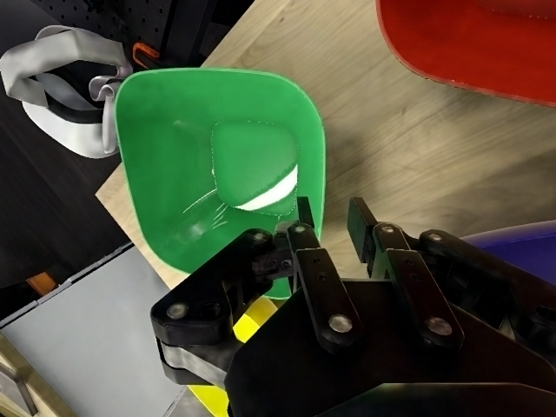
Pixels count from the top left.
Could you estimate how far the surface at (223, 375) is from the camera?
75 millimeters
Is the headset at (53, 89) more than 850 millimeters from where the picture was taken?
no
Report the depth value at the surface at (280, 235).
131 millimeters
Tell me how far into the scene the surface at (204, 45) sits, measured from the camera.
1190 millimeters
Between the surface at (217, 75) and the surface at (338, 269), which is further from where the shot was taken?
the surface at (338, 269)
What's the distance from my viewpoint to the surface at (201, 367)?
79 millimeters
